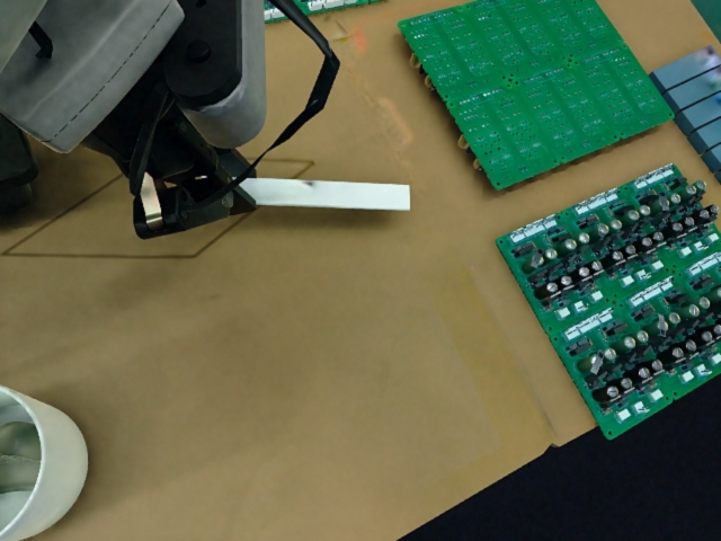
Operator: Report the depth difference of the green circuit board seen at (526, 113) with respect to the white flat stick seen at (268, 186). No need to be exact. Say it as you would aloud.
Robot: Ten centimetres
Operator: Estimate depth: the spot at (592, 245). No need to be exact. Say it as you would aloud.
Robot: Forty-eight centimetres
Operator: depth from camera for the spot at (228, 106)
No need to be exact. Say it as you would aloud.
Robot: Twenty centimetres
Operator: Who is nearer to the camera, the spot at (124, 268) or the spot at (531, 99)?
Robot: The spot at (124, 268)
